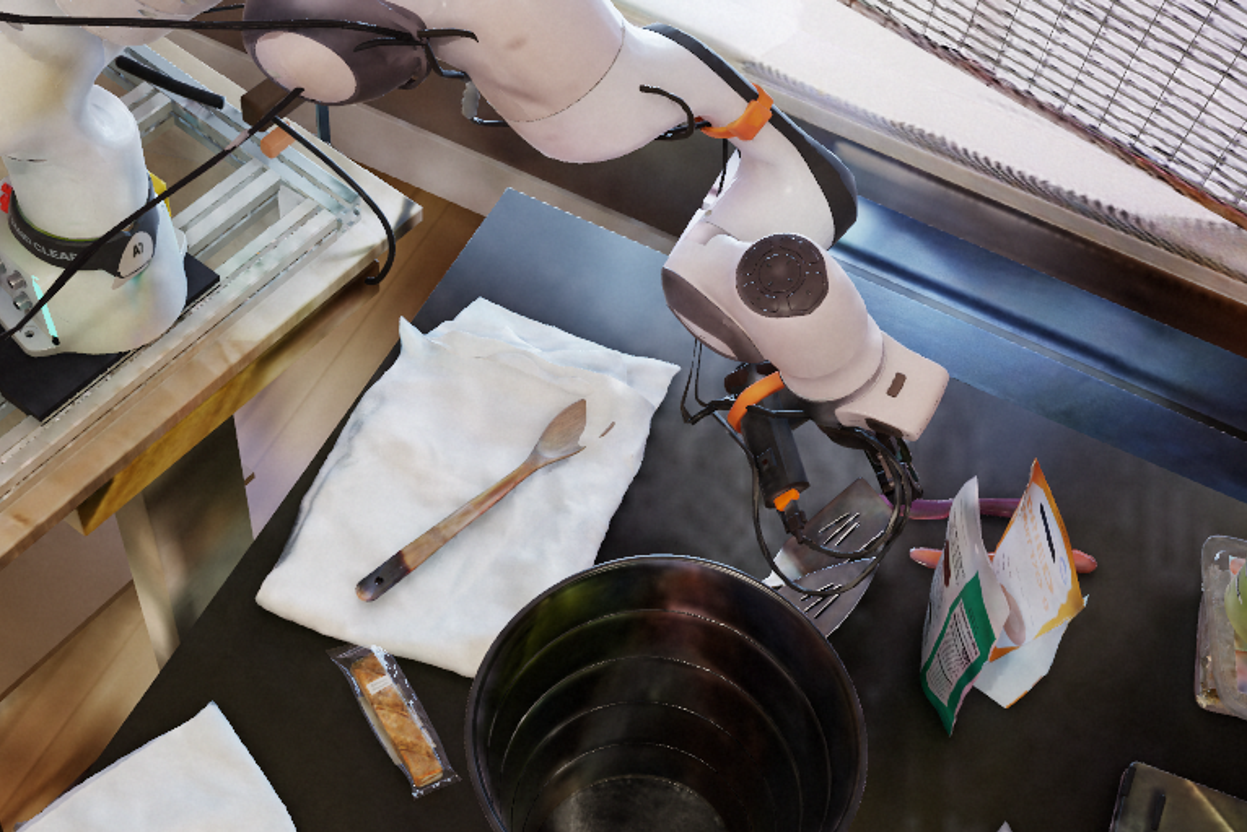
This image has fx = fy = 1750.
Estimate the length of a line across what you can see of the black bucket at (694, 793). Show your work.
Real size ≈ 27.7 cm
Opposite edges: (491, 826), (844, 668)
Apparent size = sqrt((844 - 491)^2 + (826 - 668)^2) = 387 px
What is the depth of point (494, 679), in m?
1.218
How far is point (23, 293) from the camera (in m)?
1.552
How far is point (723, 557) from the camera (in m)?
1.596
